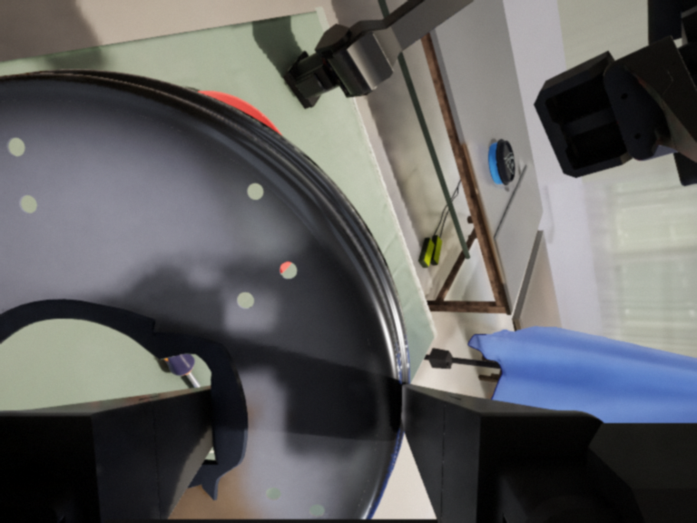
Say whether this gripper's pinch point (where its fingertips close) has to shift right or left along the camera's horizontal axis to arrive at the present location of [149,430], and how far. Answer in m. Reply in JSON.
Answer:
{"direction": "left", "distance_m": 0.041}

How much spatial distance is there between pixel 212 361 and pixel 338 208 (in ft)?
0.222

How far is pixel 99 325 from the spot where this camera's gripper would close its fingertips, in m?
0.320

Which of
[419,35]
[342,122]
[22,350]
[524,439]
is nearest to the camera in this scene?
[524,439]

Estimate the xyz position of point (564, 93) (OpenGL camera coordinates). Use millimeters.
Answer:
(133, 104, -230)

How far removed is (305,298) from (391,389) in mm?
45

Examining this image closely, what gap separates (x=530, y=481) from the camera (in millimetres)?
73

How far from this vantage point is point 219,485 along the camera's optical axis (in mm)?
136

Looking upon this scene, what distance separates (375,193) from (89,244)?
672 millimetres

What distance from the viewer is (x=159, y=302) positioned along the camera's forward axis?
0.123 meters

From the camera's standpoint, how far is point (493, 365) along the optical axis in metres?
1.718

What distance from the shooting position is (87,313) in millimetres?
123

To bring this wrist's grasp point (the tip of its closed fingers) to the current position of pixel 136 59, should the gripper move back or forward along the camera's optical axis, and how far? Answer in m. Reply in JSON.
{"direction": "forward", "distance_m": 0.259}

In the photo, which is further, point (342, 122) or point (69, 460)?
point (342, 122)

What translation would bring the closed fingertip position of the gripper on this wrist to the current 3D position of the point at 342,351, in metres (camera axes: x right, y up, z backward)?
(0.009, 0.023, 0.025)

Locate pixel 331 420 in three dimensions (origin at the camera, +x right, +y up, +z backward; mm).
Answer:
(-6, -56, -132)

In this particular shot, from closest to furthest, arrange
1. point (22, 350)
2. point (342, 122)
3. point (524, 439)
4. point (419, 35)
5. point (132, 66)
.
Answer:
point (524, 439) → point (22, 350) → point (132, 66) → point (419, 35) → point (342, 122)

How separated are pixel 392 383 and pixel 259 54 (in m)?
0.558

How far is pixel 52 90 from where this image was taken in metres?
0.113

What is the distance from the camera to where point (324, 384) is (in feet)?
0.423

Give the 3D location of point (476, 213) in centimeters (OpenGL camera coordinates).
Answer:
(64.9, 24.1, -189.1)

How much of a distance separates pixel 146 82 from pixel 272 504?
0.156 metres

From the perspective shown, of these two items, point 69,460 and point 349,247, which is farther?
point 349,247

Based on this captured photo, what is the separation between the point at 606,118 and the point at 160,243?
0.244m

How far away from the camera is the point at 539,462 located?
0.257 ft

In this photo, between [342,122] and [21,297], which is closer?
[21,297]

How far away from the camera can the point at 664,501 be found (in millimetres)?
56
